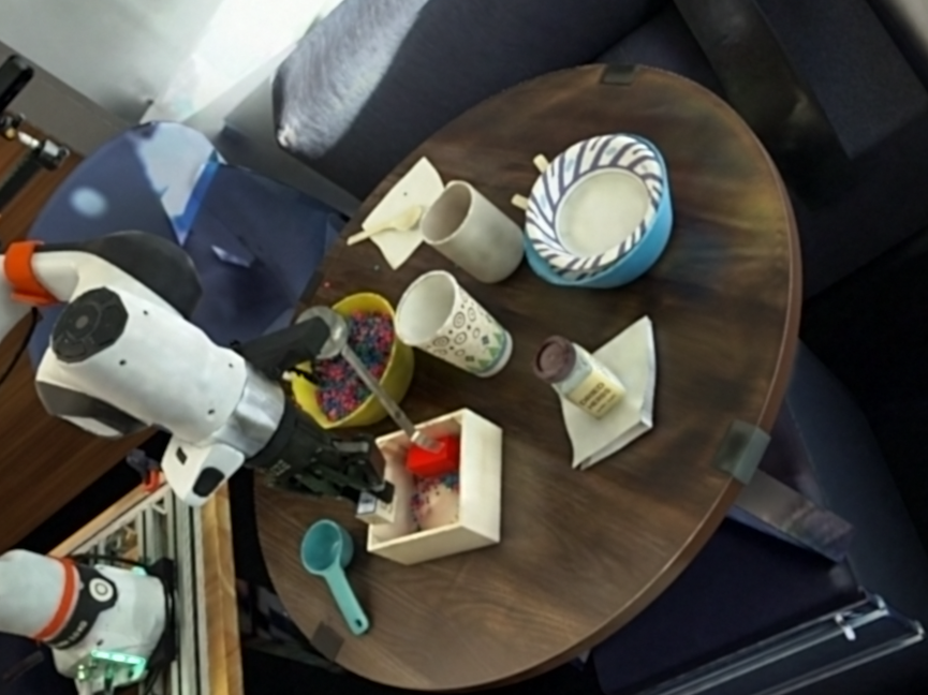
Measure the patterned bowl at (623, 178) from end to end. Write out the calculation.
True size ≈ 15.2 cm
Edges: (541, 255), (647, 149)
Size in the image = √((647 − 541)² + (255 − 149)²) = 150 px
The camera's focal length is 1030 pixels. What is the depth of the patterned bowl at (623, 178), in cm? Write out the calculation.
Depth = focal length × true size ÷ size in the image = 1030 × 15.2 ÷ 150 = 104.4 cm
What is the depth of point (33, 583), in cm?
139.2
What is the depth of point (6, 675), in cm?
149.1
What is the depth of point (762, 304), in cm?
98.7
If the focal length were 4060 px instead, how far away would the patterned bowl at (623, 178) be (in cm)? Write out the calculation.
Depth = focal length × true size ÷ size in the image = 4060 × 15.2 ÷ 150 = 411.4 cm
